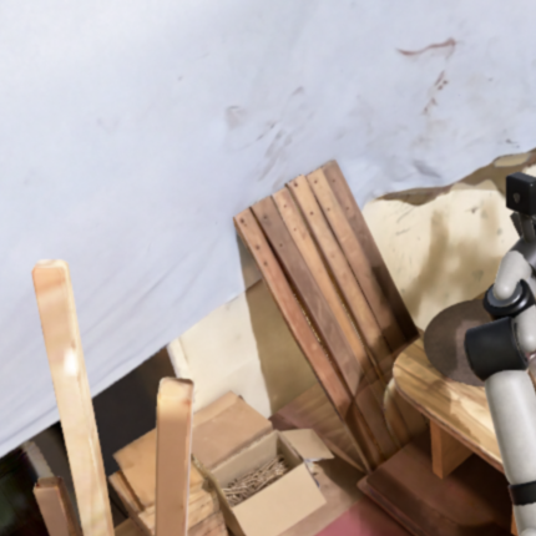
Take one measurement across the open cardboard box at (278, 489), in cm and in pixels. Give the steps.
Real span ≈ 14.1 cm
Edges: (255, 441), (295, 523)
Span in the image = √((295 - 255)² + (523 - 441)²) = 91 px
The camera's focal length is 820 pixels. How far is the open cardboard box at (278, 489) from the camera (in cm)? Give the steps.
Distance from the camera = focal length × real span / span in the image = 820 × 14.1 / 91 = 127.1 cm
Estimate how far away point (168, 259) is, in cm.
113.0
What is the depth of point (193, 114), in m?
1.034
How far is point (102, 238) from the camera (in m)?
1.043
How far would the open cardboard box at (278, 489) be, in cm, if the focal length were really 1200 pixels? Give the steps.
Distance from the camera = focal length × real span / span in the image = 1200 × 14.1 / 91 = 185.9 cm
